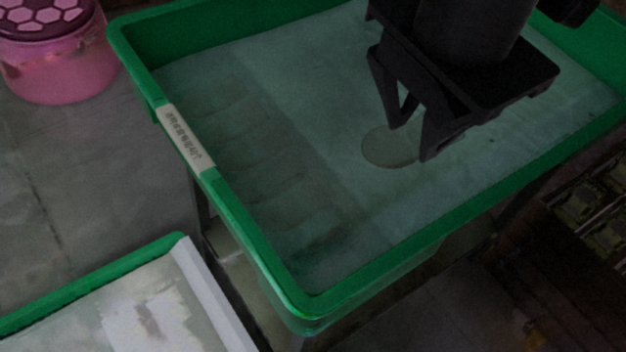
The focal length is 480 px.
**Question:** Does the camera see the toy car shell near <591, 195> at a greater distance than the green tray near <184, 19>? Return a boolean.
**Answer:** True

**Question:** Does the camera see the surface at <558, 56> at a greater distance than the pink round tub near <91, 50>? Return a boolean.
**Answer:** False

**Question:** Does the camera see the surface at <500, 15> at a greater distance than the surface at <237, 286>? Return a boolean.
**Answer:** False

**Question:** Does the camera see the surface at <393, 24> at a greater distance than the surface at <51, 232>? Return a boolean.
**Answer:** False

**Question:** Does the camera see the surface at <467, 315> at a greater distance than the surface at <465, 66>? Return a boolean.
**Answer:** True

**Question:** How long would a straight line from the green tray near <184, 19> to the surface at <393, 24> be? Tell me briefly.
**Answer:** About 324 mm apart.

